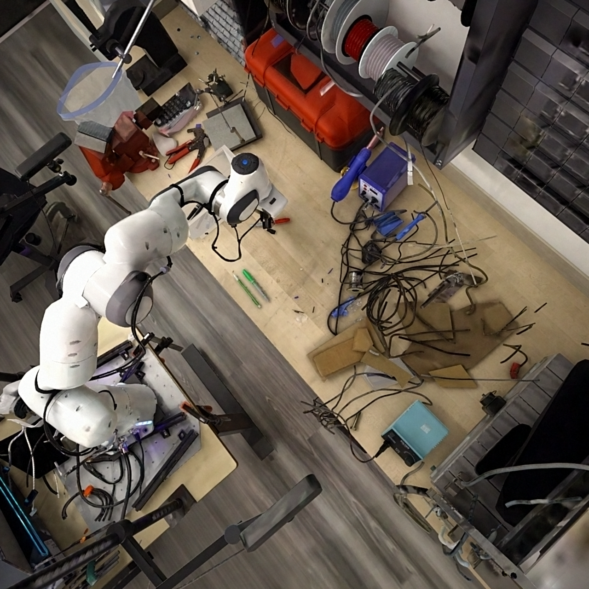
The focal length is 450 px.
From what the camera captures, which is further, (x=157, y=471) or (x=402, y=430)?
(x=157, y=471)

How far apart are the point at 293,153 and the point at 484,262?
716mm

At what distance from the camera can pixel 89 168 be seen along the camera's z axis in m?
2.759

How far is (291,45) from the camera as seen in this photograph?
1378 millimetres

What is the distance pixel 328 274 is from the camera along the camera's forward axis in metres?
1.405

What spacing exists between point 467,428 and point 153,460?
0.919 m

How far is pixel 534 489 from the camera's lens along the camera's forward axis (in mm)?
1002

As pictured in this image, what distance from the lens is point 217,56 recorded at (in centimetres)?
167.5

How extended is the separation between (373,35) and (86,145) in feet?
3.198

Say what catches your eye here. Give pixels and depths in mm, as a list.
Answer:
- cardboard sheet (341, 354): 1304 mm
- red bench vise (127, 147): 1499 mm
- light blue box (418, 441): 1173 mm

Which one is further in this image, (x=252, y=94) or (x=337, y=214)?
(x=252, y=94)

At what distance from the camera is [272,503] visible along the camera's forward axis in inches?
84.04

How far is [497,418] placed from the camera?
112.9 centimetres

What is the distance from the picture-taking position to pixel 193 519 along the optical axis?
216.6cm

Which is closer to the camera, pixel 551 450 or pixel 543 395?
pixel 551 450

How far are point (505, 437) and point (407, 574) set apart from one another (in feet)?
4.190

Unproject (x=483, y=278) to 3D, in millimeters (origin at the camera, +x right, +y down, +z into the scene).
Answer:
(565, -47, 1335)

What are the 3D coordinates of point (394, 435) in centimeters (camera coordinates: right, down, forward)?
(26.6, 37.6, 119.0)
